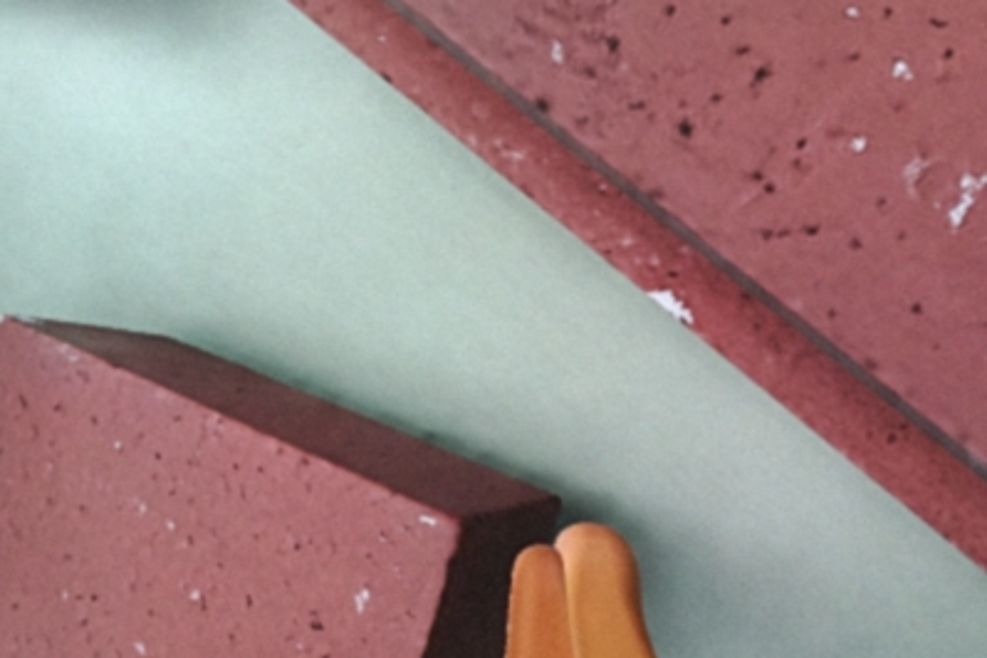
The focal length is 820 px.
How far forward must the end effector still travel before its fingertips draw level with the point at <923, 199>? Report lengths in cm.
roughly 2.3 centimetres
Whether the point at <923, 199> is to the gripper's right.
yep
